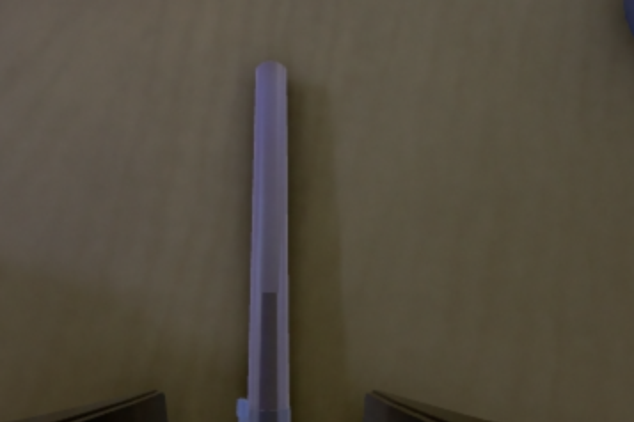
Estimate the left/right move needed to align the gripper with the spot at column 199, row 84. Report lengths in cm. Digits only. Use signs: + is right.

-2.5

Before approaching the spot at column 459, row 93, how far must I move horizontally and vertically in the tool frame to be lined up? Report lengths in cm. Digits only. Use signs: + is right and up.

(6.4, 4.9)

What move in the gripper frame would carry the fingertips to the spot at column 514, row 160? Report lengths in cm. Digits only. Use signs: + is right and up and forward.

(7.8, 3.0, 6.6)

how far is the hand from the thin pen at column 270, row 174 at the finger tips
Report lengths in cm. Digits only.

6.0

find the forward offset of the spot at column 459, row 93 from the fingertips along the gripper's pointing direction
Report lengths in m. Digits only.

0.082

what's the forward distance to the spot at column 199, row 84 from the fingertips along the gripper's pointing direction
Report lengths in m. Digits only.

0.083

